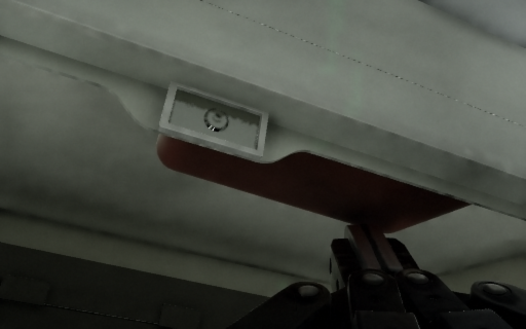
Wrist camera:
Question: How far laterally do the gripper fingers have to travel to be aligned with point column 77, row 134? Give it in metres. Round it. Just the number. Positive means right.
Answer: -0.12

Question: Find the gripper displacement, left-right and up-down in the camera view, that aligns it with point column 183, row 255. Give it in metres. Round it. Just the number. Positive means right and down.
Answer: -0.09, 0.09

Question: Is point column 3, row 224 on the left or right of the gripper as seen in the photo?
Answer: left

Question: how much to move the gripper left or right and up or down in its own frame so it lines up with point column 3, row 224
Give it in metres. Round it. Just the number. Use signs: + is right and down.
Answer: -0.22, 0.05

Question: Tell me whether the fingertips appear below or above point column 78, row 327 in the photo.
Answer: above

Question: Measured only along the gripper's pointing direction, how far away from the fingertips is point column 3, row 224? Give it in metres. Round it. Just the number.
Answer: 0.16

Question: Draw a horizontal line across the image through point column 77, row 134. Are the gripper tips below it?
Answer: yes

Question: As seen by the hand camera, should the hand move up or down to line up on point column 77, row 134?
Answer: up

